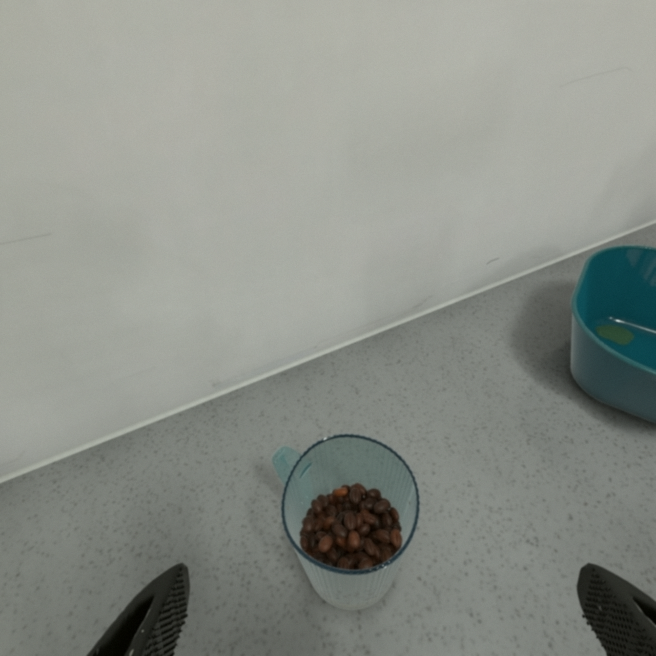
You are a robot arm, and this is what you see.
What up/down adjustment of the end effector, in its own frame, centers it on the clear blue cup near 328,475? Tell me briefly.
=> Go 0.097m down.
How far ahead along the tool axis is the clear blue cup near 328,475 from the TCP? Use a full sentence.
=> Depth-wise, along the approach, the clear blue cup lies in front of the fingers by 0.178m.
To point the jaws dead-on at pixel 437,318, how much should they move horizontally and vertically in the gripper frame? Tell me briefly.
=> Shift 0.127m right and 0.039m down.
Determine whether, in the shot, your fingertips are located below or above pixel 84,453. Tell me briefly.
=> In the shot, the fingertips are below pixel 84,453.
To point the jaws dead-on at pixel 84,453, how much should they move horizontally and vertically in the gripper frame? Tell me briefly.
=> Move 0.255m left and 0.138m down.
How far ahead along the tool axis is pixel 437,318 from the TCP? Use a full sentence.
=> Depth-wise, along the approach, pixel 437,318 lies in front of the fingers by 0.423m.
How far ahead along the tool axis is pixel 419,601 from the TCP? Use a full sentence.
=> Depth-wise, along the approach, pixel 419,601 lies in front of the fingers by 0.153m.
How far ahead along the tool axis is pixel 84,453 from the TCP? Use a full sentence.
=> Depth-wise, along the approach, pixel 84,453 lies in front of the fingers by 0.271m.
